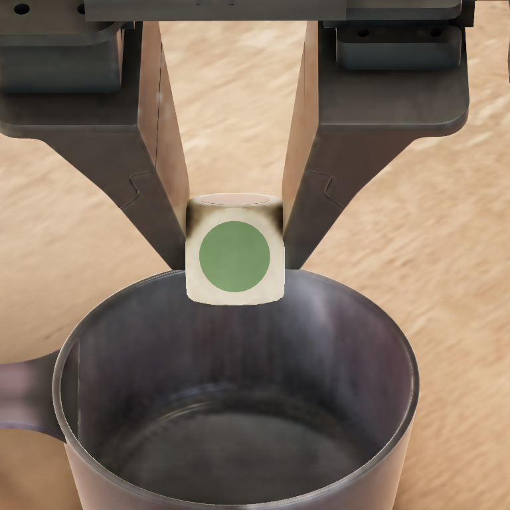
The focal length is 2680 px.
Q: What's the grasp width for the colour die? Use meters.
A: 0.021
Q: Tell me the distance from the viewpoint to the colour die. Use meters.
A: 0.563
